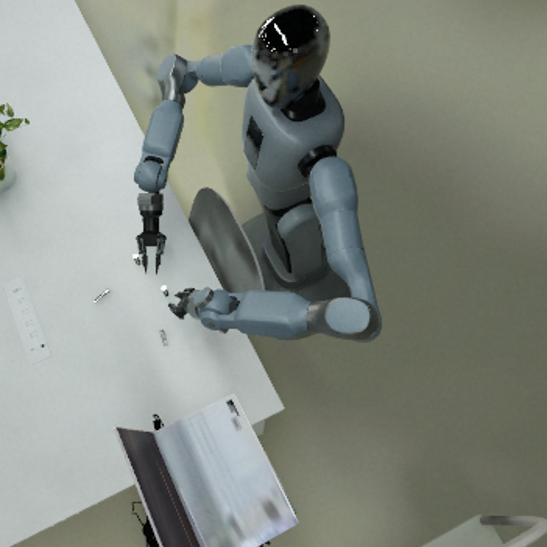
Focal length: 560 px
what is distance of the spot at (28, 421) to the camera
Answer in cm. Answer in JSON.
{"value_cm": 160}
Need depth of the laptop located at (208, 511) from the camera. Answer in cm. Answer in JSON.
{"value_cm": 138}
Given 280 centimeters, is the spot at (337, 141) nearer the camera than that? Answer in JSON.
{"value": true}
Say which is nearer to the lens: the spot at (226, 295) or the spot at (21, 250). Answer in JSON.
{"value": "spot at (226, 295)"}
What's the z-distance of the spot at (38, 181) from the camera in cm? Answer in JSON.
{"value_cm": 191}
